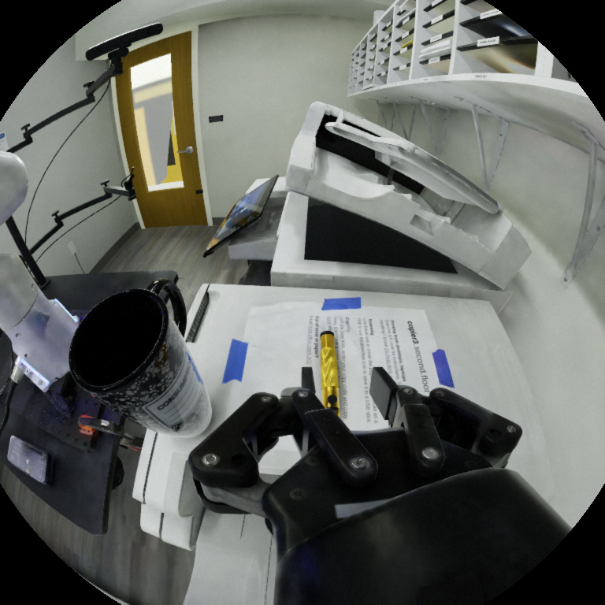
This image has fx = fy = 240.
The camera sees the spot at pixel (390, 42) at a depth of 48.4cm.
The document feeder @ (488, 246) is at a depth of 34.8cm.
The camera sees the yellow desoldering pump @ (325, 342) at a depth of 29.9cm.
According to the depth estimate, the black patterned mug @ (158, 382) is 12.7cm from the camera.
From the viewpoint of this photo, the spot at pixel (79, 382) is 9.9cm away.
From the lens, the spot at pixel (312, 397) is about 11.3cm away.
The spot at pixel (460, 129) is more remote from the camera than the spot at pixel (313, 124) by 16.2cm.
